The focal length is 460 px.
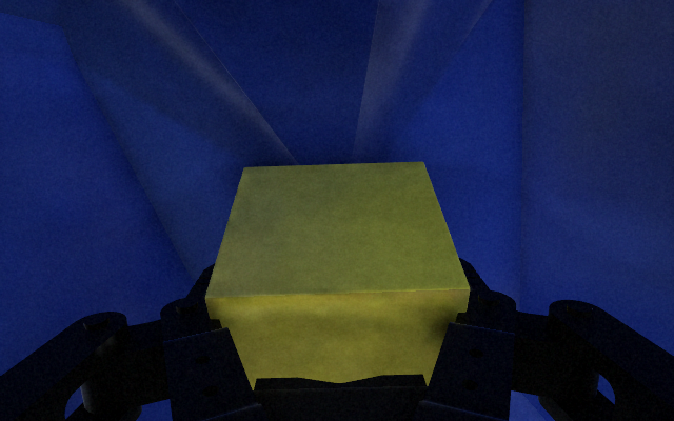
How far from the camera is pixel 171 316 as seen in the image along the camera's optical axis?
0.10 metres

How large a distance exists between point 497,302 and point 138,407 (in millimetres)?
87

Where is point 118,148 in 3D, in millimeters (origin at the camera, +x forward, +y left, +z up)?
(165, 78, 22)

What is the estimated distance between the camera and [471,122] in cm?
16.1

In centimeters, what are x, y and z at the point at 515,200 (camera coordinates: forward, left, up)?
(17.9, -7.0, 0.4)

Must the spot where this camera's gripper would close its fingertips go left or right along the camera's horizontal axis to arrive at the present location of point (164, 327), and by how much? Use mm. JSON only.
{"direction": "left", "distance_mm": 37}

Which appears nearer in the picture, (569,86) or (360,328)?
(360,328)

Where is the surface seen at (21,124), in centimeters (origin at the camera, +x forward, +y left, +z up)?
(14.0, 9.6, 2.6)

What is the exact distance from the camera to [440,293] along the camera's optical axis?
0.10 metres

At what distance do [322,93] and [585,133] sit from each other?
84 mm

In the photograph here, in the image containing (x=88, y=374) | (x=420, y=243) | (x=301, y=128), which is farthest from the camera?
(x=301, y=128)

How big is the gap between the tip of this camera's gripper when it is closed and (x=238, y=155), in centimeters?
5.8

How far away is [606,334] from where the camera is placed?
9.4 cm

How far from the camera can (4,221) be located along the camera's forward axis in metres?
0.14

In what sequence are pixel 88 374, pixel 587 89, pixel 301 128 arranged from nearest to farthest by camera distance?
pixel 88 374 < pixel 587 89 < pixel 301 128

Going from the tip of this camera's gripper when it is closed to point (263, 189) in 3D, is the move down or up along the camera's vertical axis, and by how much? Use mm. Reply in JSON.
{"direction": "up", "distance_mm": 28}

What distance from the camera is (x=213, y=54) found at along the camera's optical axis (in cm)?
14.7

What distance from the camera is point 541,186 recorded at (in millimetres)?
168

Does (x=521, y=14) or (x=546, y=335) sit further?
(x=521, y=14)

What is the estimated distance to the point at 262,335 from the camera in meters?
0.11

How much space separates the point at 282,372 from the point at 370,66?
0.10 meters

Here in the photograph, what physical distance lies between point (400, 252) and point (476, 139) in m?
0.07

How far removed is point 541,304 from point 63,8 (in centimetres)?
20.8

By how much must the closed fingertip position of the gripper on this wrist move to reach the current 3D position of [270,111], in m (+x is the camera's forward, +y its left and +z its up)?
(0.007, 0.023, 0.056)

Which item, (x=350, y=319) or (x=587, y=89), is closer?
(x=350, y=319)

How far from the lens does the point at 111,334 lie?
98mm

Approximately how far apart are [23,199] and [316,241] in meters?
0.10
